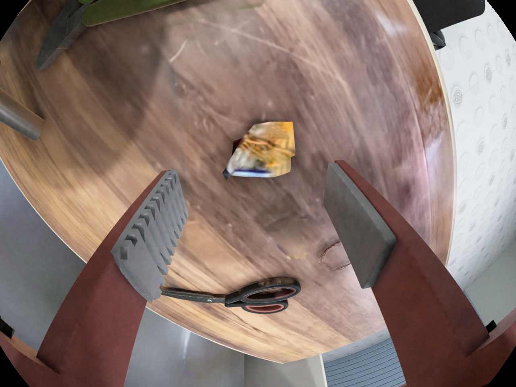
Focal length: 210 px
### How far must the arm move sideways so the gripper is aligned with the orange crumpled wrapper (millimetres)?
right by 7 millimeters

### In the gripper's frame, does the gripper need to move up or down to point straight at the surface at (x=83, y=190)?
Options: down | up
down

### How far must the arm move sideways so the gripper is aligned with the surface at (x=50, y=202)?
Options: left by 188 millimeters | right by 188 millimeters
left by 188 millimeters

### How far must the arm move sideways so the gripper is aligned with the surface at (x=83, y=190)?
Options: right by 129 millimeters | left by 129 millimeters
left by 129 millimeters

